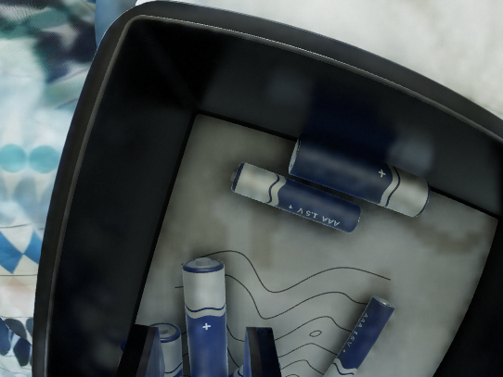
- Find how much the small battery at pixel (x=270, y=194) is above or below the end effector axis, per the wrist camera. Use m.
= up 0.039
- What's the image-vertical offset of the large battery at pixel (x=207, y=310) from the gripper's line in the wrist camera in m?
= up 0.003
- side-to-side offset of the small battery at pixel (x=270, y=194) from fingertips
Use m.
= right 0.020
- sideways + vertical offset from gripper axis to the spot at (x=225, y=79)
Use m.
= right 0.006; up 0.073
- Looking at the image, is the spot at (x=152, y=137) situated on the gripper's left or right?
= left
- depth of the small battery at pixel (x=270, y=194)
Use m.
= 0.093
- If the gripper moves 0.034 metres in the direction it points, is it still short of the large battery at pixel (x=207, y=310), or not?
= no
